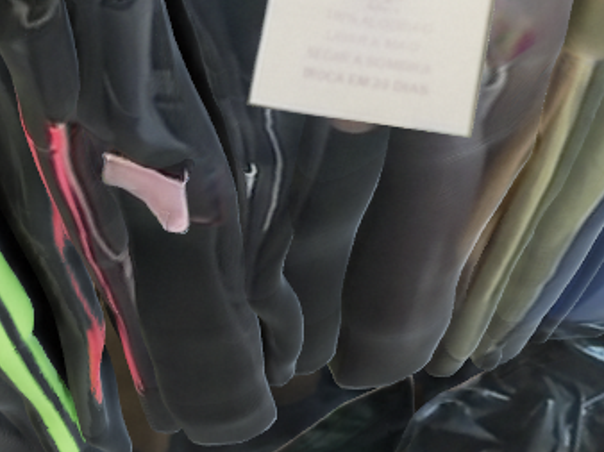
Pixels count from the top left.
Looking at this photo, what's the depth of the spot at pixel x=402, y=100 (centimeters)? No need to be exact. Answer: Approx. 27cm
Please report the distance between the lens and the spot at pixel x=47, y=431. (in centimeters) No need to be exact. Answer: Approx. 77cm
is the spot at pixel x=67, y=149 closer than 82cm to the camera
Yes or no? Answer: Yes
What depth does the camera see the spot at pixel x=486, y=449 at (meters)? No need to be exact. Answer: Approx. 1.04m
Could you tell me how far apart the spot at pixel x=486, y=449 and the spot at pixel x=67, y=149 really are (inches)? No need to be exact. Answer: Approx. 27in
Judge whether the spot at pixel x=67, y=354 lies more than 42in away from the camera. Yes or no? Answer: No
